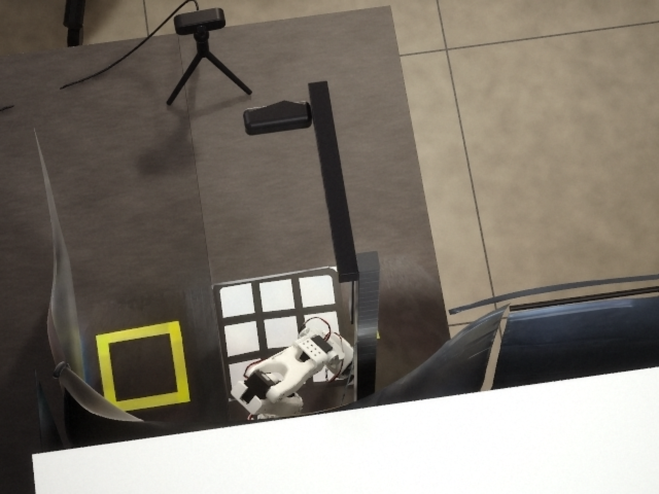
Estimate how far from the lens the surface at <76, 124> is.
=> Maybe 353cm.
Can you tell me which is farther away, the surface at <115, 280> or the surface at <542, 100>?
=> Probably the surface at <542, 100>.
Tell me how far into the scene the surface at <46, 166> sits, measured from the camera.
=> I'd say 350cm.
